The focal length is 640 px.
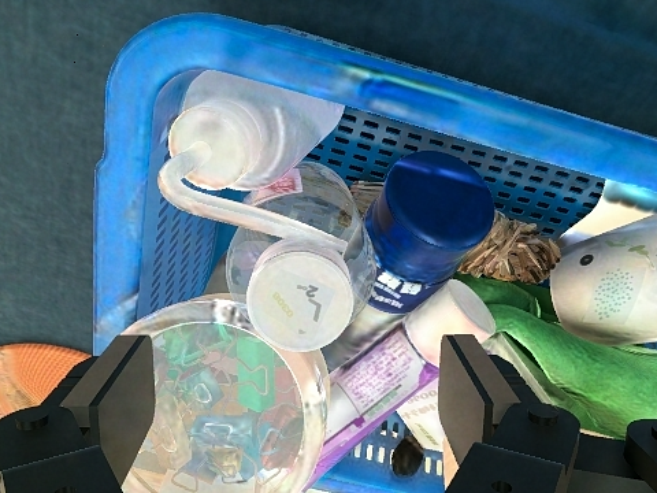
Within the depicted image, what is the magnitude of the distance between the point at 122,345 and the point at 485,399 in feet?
0.25

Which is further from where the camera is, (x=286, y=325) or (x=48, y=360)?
(x=48, y=360)

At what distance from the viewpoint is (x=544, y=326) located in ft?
1.08

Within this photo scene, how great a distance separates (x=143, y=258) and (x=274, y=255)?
0.11 metres

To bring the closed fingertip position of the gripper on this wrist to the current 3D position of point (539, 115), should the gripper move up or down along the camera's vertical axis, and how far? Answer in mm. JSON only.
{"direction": "up", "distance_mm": 74}

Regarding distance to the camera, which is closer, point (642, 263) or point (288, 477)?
point (288, 477)

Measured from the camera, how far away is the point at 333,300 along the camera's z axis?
195mm

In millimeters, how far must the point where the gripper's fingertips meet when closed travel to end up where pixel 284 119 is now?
122

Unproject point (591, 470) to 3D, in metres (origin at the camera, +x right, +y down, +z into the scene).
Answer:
(0.042, 0.035, 0.100)

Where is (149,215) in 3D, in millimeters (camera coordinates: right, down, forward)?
(-74, -13, 266)

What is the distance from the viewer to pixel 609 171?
0.730 feet

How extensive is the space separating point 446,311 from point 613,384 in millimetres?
100

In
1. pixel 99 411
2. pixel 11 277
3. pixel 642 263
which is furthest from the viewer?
pixel 11 277

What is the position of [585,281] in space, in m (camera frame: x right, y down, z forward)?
(0.130, 0.018, 0.322)

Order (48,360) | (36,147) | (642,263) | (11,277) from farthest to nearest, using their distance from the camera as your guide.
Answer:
(48,360) → (11,277) → (36,147) → (642,263)

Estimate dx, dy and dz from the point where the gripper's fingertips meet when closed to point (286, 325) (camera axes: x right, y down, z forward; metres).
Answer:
(-0.006, -0.006, 0.046)

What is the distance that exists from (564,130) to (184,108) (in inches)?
5.65

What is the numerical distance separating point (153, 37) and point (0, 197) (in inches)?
9.51

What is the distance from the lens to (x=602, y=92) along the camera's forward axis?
1.028ft

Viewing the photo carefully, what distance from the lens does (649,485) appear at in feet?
0.31

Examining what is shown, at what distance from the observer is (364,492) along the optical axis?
1.261 ft

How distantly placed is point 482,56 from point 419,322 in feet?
0.43

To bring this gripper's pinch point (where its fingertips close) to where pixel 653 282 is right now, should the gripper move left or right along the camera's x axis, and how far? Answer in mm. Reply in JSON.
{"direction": "right", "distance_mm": 161}

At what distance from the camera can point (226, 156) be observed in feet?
0.76

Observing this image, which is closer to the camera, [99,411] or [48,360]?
[99,411]

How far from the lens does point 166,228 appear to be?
29.4 centimetres

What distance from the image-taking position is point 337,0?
0.30 metres
